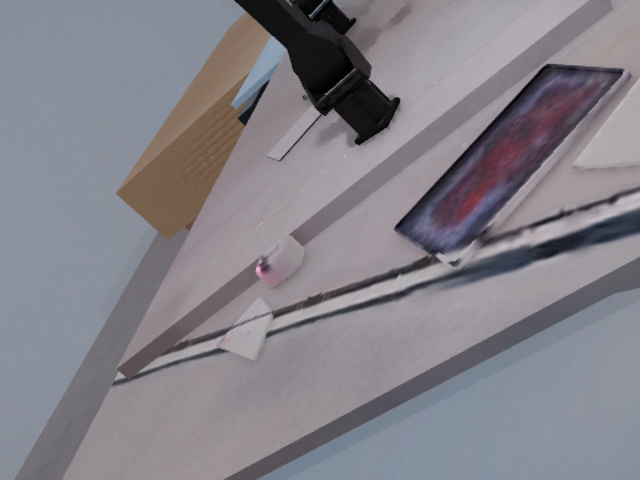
Where along the depth axis is the small whitish block at (288, 260), counting from the camera, in centimeters? No need to be exact. Answer in JSON.
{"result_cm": 125}
What's the spatial distance between the spot at pixel (564, 67) and the small whitish block at (288, 260), in centimeters? No need to be exact. Answer in JSON.
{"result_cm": 42}
Judging from the image, how far is the spot at pixel (519, 115) from the spot at pixel (459, 196), in centimeters? No need to be exact. Answer in JSON.
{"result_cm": 12}
Please tell me the depth of the spot at pixel (276, 150) as seen from the camera. Measure in centimeters. No need to be exact. Answer in JSON.
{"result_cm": 171}
